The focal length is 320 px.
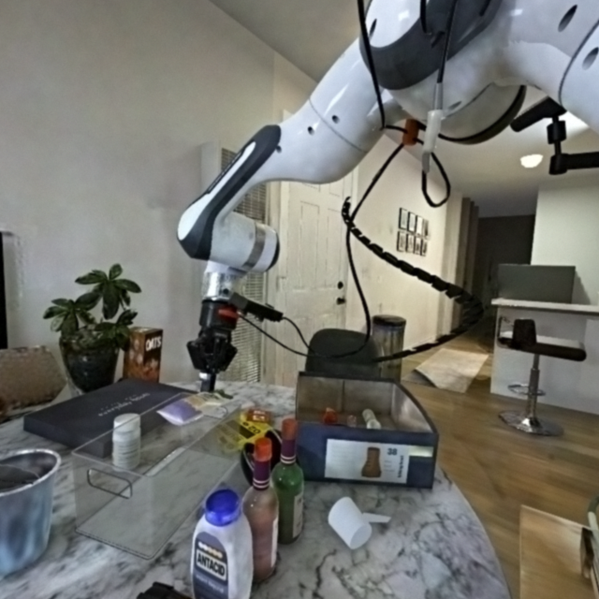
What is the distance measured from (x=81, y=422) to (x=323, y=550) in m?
0.591

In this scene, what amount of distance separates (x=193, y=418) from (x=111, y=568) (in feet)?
0.672

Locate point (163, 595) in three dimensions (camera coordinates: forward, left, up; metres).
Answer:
(0.338, 0.141, -0.306)

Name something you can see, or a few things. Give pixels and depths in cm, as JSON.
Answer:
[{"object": "plant pot", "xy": [83, 357], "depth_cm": 103.6}, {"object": "white bottle", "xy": [214, 565], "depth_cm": 36.4}, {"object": "tapered cup", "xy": [6, 515], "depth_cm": 39.7}, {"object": "fruit pouch", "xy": [199, 402], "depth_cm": 53.4}, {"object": "clear tray", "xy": [142, 463], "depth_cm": 60.7}]

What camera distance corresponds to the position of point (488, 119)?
1.165ft

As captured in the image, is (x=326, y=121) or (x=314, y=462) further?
(x=314, y=462)

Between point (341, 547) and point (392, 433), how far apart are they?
0.671 ft

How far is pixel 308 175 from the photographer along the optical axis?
1.495 feet

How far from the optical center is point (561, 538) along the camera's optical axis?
0.451 metres

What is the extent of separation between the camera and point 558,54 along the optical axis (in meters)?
0.244

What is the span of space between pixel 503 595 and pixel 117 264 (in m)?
1.250

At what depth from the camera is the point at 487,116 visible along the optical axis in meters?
0.350

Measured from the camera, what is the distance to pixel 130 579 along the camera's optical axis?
0.419 metres

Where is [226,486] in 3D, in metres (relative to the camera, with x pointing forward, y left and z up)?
(0.602, 0.134, -0.343)

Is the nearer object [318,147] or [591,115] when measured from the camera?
[591,115]

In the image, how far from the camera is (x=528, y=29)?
0.256 metres

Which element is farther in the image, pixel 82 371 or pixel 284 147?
pixel 82 371

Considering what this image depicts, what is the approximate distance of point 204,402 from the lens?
1.768ft
